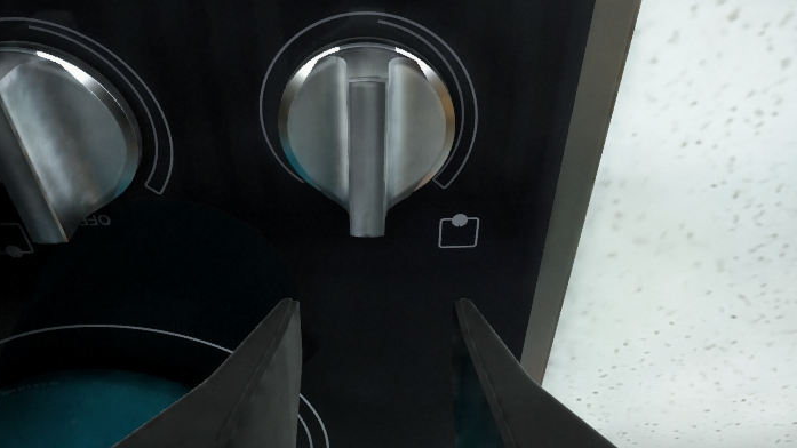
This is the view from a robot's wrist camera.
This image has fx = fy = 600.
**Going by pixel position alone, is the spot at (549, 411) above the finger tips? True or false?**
false

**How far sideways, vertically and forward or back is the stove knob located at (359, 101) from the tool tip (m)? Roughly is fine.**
left by 0.00m, up by 0.04m, forward by 0.03m

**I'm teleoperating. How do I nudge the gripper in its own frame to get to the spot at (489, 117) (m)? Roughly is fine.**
right by 0.03m, up by 0.03m, forward by 0.06m

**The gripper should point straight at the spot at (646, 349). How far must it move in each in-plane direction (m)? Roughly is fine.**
right by 0.09m, down by 0.05m

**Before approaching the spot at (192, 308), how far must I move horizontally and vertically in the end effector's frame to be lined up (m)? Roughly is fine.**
left by 0.06m, down by 0.03m

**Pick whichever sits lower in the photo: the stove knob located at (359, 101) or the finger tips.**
the finger tips

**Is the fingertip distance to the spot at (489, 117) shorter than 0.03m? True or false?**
false

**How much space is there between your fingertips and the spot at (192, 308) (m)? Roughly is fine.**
around 0.10m

